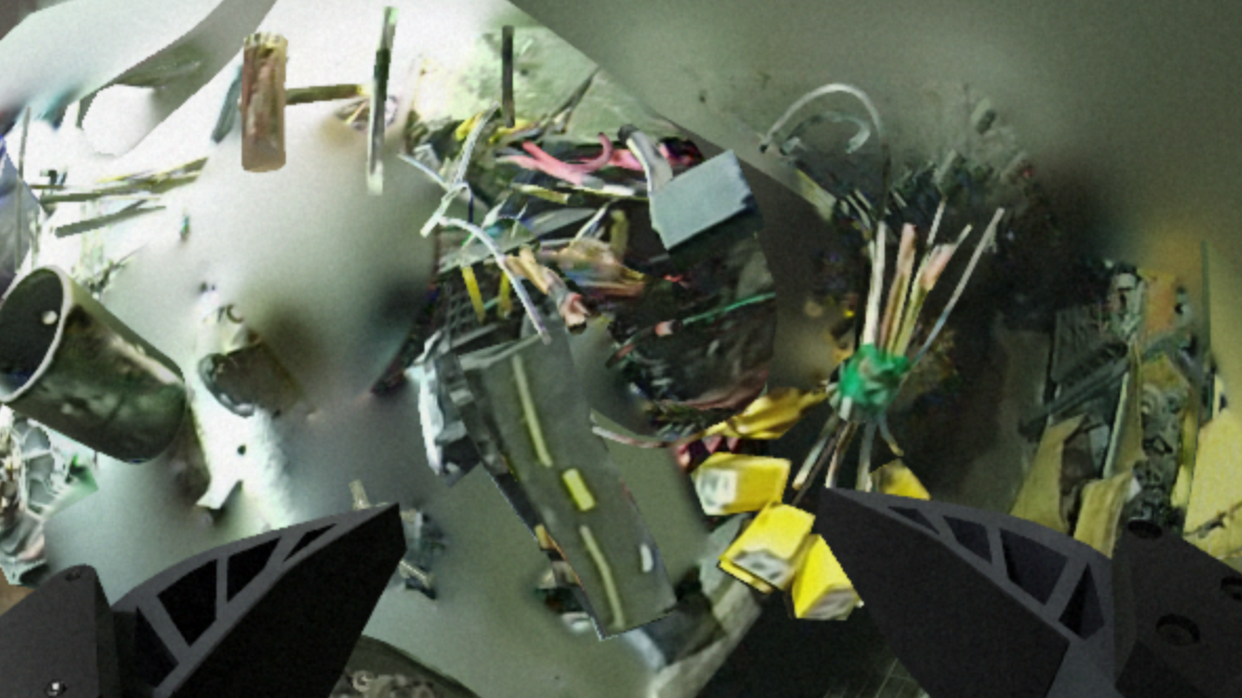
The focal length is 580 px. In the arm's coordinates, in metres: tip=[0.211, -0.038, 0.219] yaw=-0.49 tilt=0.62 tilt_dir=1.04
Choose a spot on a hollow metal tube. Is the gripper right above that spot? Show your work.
Hollow metal tube: pixel (53, 347)
Spot straight below the gripper: (597, 572)
Gap right in the picture ~ -0.292 m
Gap up in the picture ~ 0.087 m
Picture right, in the arm's axes = (cos(yaw), sin(yaw)) = (cos(-0.49), sin(-0.49)) = (0.882, -0.471)
Picture up, in the arm's axes = (-sin(yaw), cos(yaw)) = (0.471, 0.882)
Move = gap right * picture right + gap up * picture up = -0.292 * (0.882, -0.471) + 0.087 * (0.471, 0.882) = (-0.217, 0.214) m
New position = tip + move = (0.211, -0.038) + (-0.217, 0.214) = (-0.006, 0.176) m
Distance to move = sqrt((-0.217)**2 + 0.214**2) = 0.305 m
Lined up (within 0.02 m)? 0.305 >= 0.02, so no
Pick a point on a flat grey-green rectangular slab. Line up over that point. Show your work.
Flat grey-green rectangular slab: pixel (499, 387)
Spot straight below the gripper: (597, 572)
Gap right in the picture ~ -0.039 m
Gap up in the picture ~ 0.078 m
Picture right, in the arm's axes = (cos(yaw), sin(yaw)) = (cos(-0.49), sin(-0.49)) = (0.882, -0.471)
Picture up, in the arm's axes = (-sin(yaw), cos(yaw)) = (0.471, 0.882)
Move = gap right * picture right + gap up * picture up = -0.039 * (0.882, -0.471) + 0.078 * (0.471, 0.882) = (0.002, 0.087) m
New position = tip + move = (0.211, -0.038) + (0.002, 0.087) = (0.213, 0.049) m
Distance to move = sqrt(0.002**2 + 0.087**2) = 0.087 m
Lined up before moving (within 0.02 m)? 0.087 >= 0.02, so no
